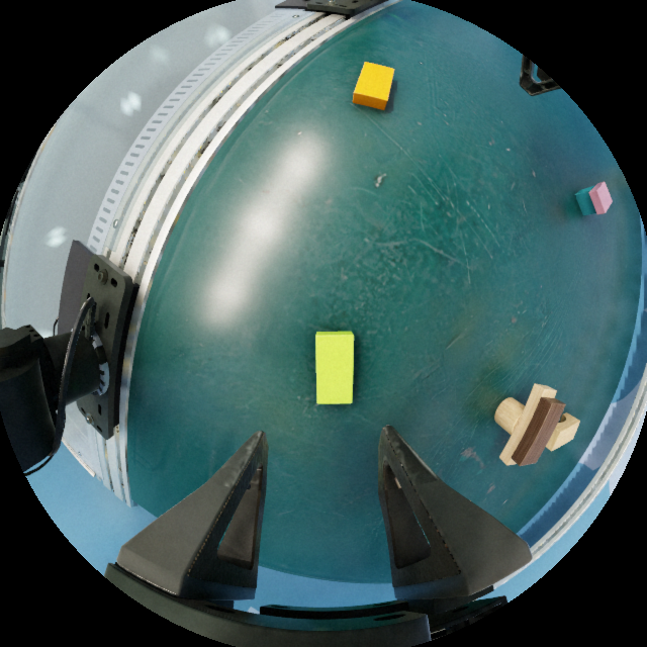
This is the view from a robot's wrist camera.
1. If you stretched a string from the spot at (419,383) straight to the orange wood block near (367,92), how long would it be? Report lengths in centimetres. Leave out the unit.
24.0
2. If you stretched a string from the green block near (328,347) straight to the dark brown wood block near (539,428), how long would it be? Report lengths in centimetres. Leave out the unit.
18.0
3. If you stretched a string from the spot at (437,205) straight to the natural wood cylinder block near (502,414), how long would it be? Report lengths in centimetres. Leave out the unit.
19.0
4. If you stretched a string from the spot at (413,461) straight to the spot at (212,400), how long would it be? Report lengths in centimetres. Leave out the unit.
16.2
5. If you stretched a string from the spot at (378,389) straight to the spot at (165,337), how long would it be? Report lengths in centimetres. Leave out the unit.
17.8
